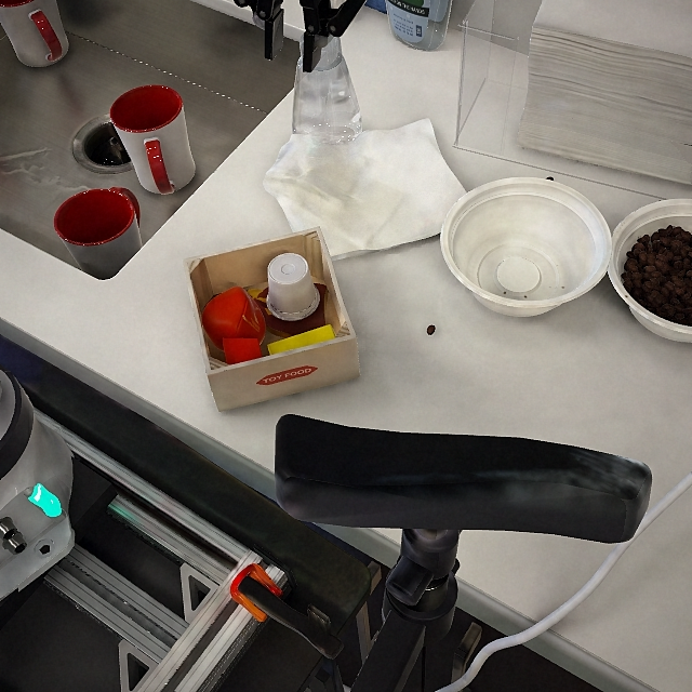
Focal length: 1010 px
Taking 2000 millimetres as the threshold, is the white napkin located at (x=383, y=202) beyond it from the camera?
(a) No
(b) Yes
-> a
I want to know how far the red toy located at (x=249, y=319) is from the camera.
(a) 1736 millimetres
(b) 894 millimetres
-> b
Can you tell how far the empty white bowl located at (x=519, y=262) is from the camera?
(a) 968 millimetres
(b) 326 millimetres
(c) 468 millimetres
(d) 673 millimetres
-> a
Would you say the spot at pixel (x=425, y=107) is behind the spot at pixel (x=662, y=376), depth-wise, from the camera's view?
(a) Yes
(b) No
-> a
